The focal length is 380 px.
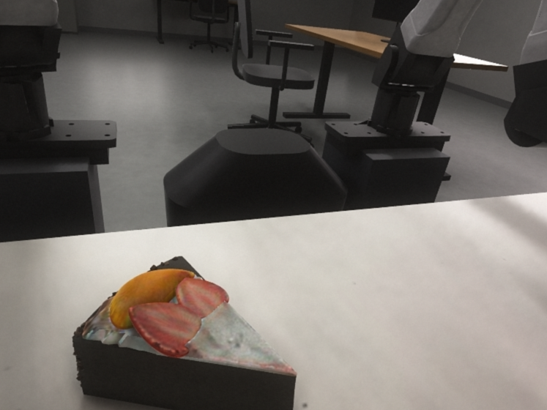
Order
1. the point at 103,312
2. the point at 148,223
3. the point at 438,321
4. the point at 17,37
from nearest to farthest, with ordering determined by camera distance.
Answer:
the point at 103,312
the point at 438,321
the point at 17,37
the point at 148,223

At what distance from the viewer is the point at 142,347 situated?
171 millimetres

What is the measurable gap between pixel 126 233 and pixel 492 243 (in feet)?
1.10

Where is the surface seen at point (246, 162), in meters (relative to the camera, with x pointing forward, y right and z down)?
(0.483, -0.034, -0.053)

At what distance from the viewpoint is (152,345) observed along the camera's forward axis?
0.17 metres

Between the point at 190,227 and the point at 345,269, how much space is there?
0.14 m

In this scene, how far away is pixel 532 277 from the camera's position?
32.4 centimetres

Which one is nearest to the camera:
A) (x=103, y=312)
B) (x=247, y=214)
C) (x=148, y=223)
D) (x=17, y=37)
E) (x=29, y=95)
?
(x=103, y=312)

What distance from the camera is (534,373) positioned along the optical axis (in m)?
0.23

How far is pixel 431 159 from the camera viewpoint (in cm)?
57.0

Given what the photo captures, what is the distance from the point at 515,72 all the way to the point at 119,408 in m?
0.36

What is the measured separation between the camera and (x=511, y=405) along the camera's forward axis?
0.21 meters

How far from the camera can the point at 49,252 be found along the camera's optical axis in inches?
11.09

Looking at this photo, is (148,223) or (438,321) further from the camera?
(148,223)

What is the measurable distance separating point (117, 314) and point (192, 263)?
112 mm

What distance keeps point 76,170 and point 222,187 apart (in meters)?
0.16

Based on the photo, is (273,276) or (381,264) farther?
(381,264)

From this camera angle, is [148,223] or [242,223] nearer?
[242,223]

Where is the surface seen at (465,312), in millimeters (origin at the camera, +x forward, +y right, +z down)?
(275, 138, 78)

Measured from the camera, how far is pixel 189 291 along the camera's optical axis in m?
0.20

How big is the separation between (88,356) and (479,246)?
33.4 cm

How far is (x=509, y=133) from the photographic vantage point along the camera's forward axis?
0.31 m

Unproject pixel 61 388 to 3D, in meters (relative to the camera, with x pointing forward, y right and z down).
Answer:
(0.193, -0.106, 0.092)
